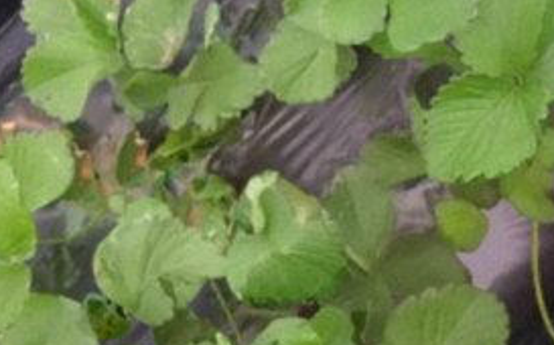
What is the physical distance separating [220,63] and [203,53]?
1.4cm

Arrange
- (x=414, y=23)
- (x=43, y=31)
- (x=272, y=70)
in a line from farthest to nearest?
1. (x=43, y=31)
2. (x=272, y=70)
3. (x=414, y=23)

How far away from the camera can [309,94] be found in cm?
77.1

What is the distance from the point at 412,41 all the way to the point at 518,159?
11.5 centimetres

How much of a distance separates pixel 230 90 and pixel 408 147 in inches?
5.24

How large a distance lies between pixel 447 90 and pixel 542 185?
0.10 metres

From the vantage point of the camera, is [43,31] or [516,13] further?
[43,31]

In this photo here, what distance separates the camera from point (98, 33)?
81.7 cm

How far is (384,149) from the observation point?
32.82 inches

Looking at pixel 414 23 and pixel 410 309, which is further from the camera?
pixel 410 309

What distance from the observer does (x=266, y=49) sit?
30.30 inches

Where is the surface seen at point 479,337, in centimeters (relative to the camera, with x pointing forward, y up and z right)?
(77.1, -10.7, 13.1)

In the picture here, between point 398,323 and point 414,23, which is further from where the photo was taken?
point 398,323

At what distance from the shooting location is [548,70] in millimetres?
774

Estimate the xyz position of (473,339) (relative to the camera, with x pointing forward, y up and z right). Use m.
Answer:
(0.770, -0.108, 0.127)

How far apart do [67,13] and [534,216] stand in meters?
0.35

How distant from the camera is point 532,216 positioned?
0.80 m

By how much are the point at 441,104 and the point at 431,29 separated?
0.233 feet

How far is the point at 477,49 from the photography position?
75.6cm

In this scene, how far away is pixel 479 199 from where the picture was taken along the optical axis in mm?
825

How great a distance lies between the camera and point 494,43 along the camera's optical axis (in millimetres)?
758

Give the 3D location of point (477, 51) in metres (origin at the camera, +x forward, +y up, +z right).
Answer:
(0.756, 0.078, 0.129)

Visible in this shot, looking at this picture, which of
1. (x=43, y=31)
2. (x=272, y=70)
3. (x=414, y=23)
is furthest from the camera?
(x=43, y=31)
